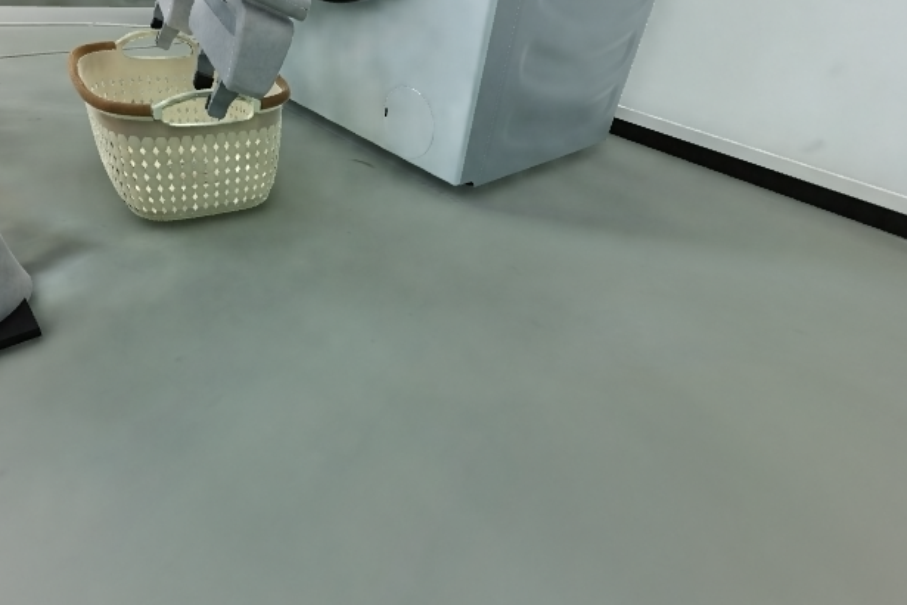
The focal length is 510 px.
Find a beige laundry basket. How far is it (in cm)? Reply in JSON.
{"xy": [220, 149], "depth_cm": 58.0}
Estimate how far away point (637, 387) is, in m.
0.47
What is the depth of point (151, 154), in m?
0.55
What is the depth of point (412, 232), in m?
0.66
